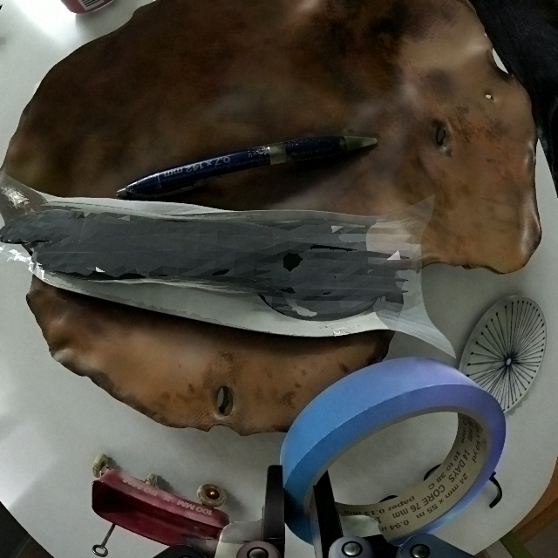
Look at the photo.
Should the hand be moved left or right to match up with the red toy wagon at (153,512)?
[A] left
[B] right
[A]
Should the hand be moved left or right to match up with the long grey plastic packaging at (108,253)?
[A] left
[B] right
[A]
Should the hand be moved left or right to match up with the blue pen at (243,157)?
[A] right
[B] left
[B]
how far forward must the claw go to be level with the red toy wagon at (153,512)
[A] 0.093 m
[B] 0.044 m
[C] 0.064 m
[B]
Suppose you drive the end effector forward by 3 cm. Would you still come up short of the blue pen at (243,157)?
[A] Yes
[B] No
[A]
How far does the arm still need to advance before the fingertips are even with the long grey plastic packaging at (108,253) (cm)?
1.7 cm
